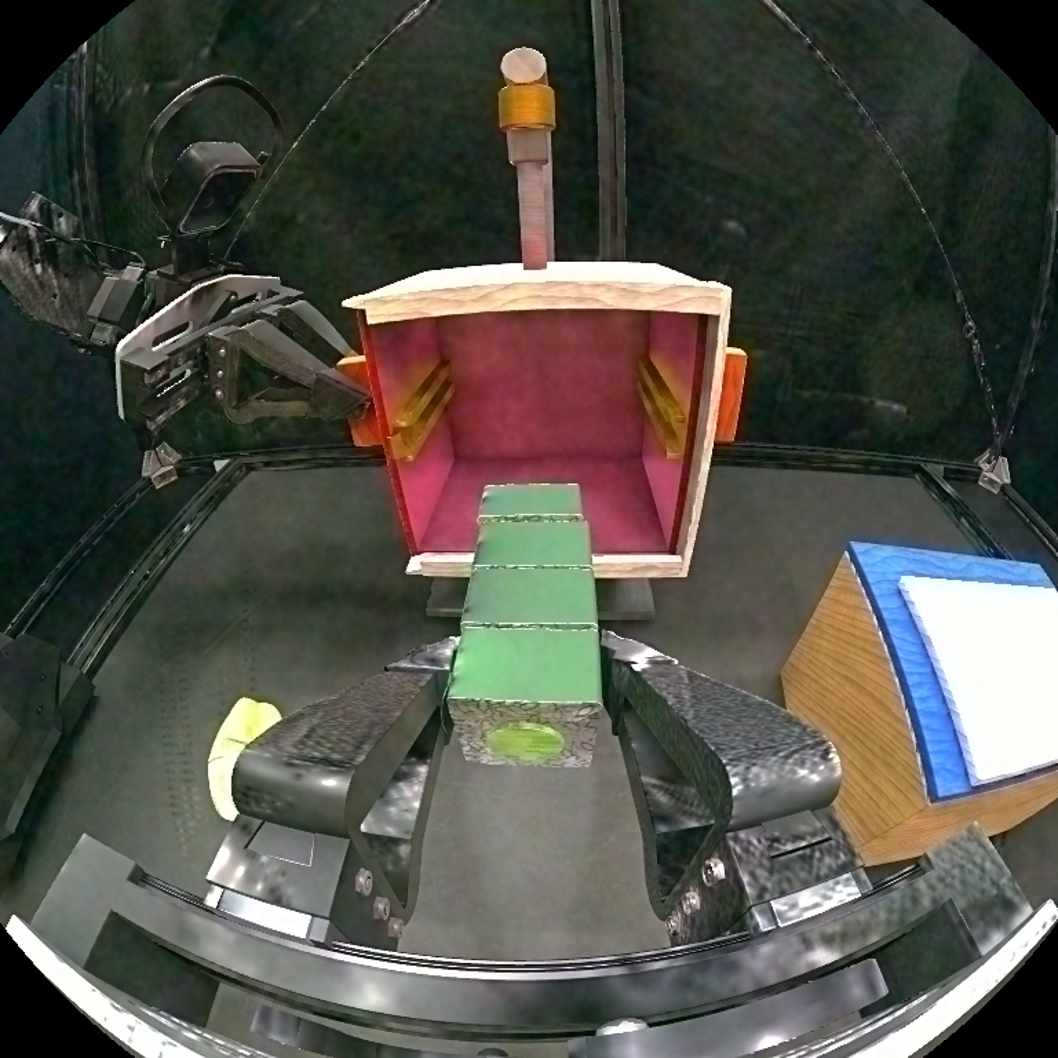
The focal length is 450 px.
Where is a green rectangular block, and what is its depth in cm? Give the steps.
Location: (555, 547)
Opposite edges: (475, 546), (590, 545)
Span in the image = √((590 − 475)² + (546 − 545)²) = 115 px
Physical span ≈ 3.5 cm
Depth = focal length × physical span / span in the image = 450 × 3.5 / 115 = 13.7 cm
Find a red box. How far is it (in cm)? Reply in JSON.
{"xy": [442, 360], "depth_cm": 28.2}
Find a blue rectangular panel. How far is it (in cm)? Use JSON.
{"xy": [949, 758], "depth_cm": 9.0}
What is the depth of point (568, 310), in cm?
25.7
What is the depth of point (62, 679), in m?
0.192
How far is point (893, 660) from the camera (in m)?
0.129
